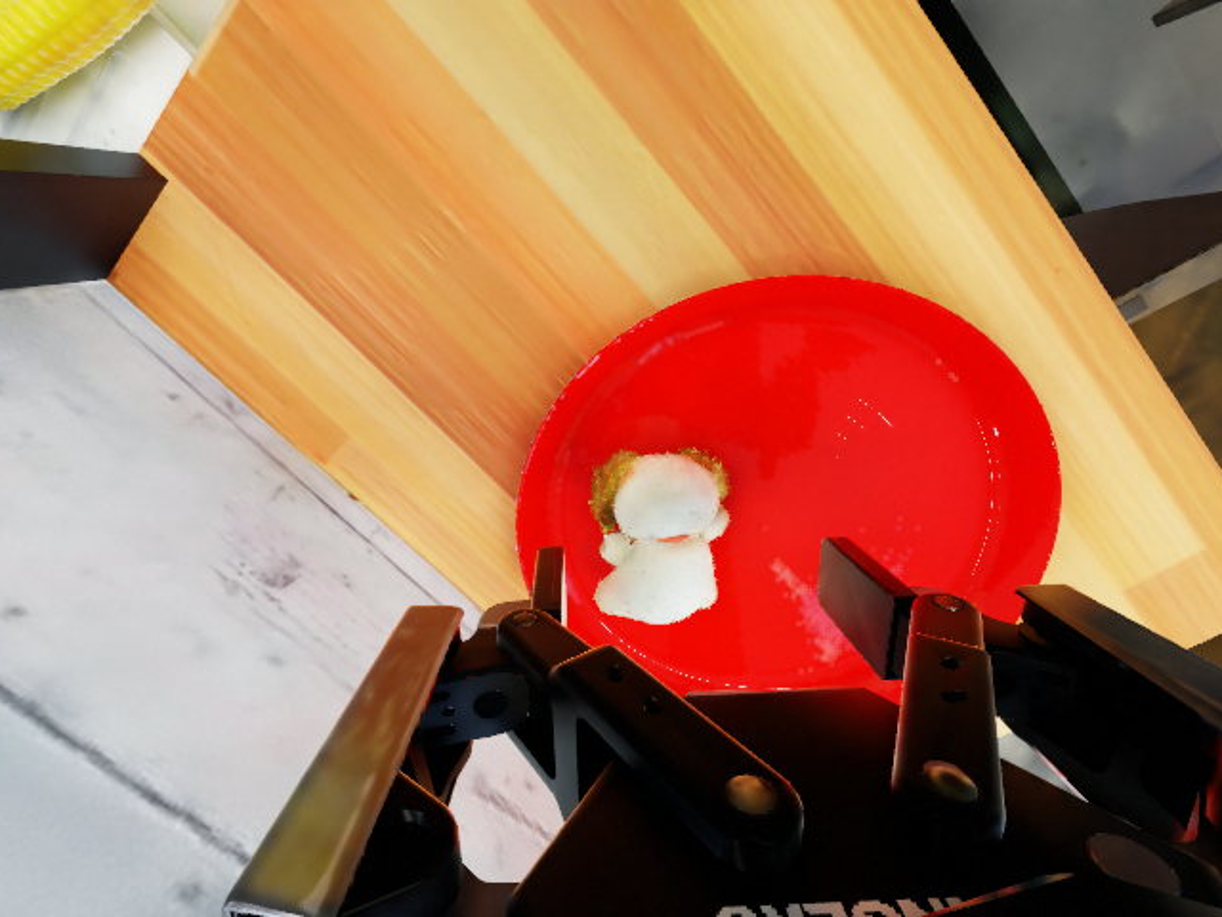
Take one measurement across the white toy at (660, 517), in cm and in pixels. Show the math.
Actual span: about 5.6 cm
Endpoints: (657, 454), (666, 622)
Apparent span = sqrt((666 - 657)^2 + (622 - 454)^2) = 168 px
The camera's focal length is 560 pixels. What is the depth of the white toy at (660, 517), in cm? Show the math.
Depth = focal length * actual span / apparent span = 560 * 5.6 / 168 = 18.7 cm
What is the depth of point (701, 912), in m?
0.060
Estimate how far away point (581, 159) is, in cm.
17.4
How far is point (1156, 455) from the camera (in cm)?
19.1
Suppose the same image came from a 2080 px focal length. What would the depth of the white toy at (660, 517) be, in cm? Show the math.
Depth = focal length * actual span / apparent span = 2080 * 5.6 / 168 = 69.3 cm
